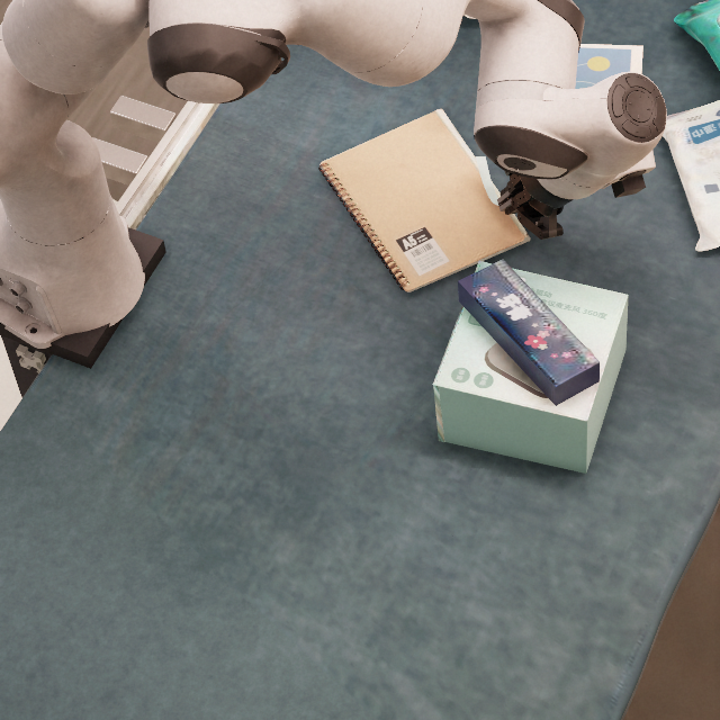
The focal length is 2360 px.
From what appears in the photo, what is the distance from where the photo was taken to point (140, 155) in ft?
9.010

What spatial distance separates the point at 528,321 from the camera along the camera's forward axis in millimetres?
2367

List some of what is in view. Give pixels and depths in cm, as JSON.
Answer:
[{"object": "brown spiral notebook", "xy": [429, 192], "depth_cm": 263.1}, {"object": "dark blue long box", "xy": [494, 311], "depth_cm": 237.7}, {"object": "green box", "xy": [515, 423], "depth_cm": 238.4}]

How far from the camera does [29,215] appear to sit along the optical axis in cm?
239.6

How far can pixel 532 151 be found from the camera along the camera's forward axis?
227.0cm

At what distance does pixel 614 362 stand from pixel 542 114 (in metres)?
0.311

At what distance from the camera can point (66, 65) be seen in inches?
83.60

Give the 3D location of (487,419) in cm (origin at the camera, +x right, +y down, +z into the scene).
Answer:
(13.0, 6.0, 239.4)

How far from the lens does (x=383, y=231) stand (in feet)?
8.547

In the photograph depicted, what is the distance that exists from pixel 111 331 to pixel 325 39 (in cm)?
61.4

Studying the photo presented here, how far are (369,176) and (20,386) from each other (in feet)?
1.526

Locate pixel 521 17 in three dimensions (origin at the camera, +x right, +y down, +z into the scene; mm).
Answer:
(156, -331, 2277)

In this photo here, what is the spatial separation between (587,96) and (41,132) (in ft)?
1.728

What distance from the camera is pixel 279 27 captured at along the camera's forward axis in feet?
6.642

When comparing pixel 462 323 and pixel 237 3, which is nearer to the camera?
pixel 237 3

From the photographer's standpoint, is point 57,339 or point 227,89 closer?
point 227,89

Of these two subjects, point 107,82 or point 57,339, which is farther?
point 107,82

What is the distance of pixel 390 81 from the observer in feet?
6.948
